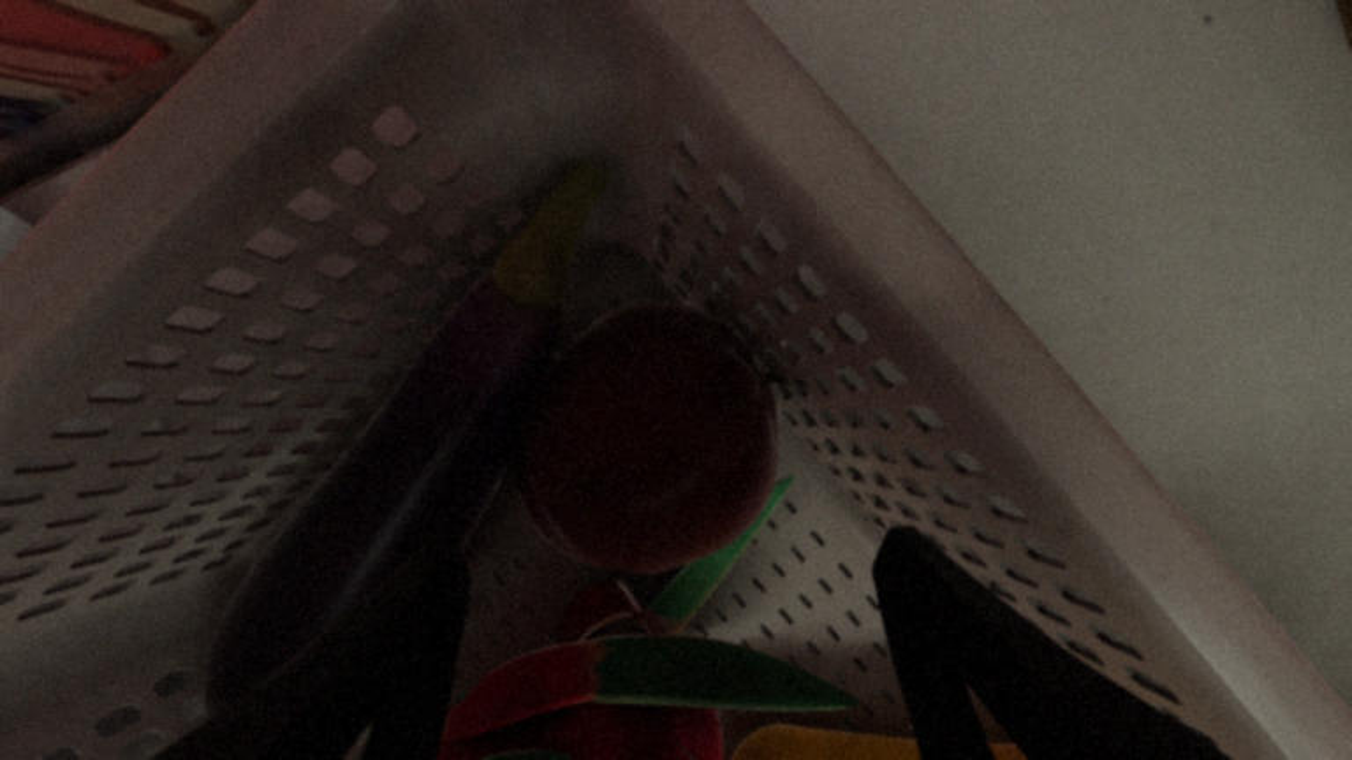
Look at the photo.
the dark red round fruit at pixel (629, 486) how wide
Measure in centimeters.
6.4 cm

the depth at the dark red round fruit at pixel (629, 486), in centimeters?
11.6 cm

